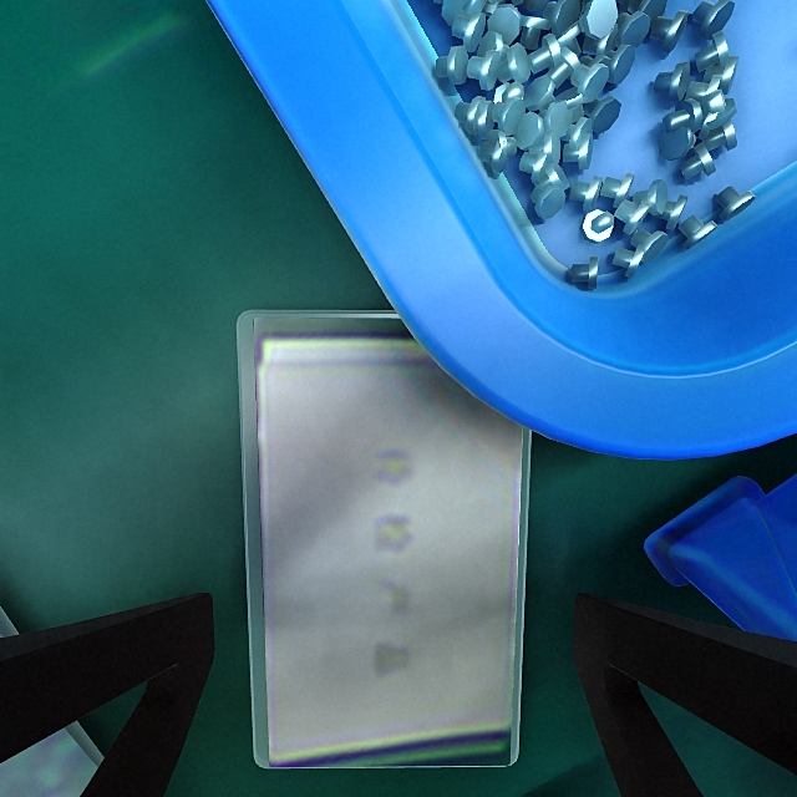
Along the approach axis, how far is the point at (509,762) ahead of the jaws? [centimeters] Approximately 0.6 centimeters
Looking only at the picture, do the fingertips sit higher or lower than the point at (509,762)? Higher
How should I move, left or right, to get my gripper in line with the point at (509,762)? Right
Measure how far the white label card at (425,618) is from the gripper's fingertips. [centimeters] Approximately 0.9 centimeters
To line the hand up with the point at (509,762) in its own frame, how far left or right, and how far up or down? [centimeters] 2.6 centimeters to the right, then 3.7 centimeters down
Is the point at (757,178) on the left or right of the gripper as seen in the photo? Right
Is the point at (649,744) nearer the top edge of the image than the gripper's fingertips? No
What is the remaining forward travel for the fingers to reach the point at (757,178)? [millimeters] Approximately 6 millimeters
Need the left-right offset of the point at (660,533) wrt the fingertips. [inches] 2.2 inches to the right
